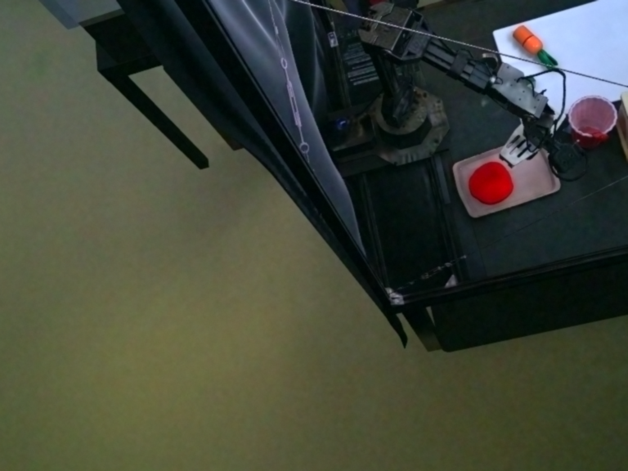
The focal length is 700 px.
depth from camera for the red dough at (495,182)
5.4 ft.
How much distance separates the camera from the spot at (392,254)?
5.4 ft.
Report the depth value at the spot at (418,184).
5.6 ft.
